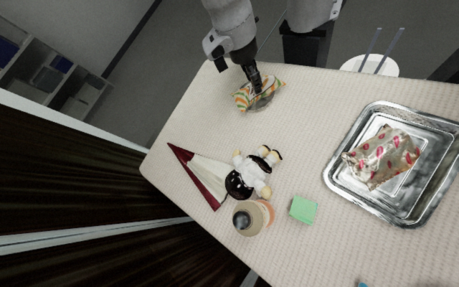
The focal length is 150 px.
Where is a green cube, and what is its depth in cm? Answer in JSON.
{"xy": [300, 204], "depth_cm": 35.0}
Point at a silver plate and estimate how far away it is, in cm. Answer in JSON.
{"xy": [260, 105], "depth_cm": 53.7}
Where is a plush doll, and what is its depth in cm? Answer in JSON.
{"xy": [249, 168], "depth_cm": 40.6}
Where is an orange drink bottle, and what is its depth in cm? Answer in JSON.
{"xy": [262, 210], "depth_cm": 28.7}
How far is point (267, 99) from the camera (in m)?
0.534
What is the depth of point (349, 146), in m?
0.391
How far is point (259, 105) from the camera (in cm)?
53.7
